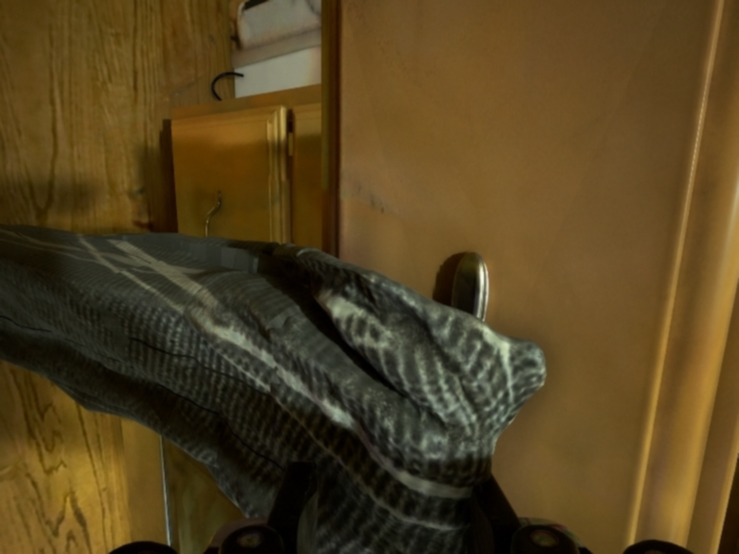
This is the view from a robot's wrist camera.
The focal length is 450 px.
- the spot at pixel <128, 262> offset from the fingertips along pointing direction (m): 0.077
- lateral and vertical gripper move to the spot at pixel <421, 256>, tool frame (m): 0.011 right, 0.070 up
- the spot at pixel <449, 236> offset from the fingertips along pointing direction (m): 0.007
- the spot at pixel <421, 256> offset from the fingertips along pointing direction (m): 0.015
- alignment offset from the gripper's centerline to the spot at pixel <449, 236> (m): 0.019 right, 0.075 up
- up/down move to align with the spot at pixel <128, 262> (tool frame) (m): 0.069 up
